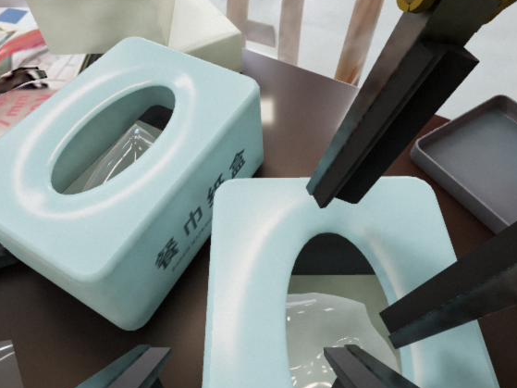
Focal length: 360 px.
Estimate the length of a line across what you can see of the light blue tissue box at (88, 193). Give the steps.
Physical span ≈ 15.5 cm
Edge pixels: (34, 269), (189, 54)
Span in the image = √((189 - 34)² + (269 - 54)²) = 265 px
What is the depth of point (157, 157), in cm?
18.9
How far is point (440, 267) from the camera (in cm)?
15.2
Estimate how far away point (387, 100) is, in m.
0.108
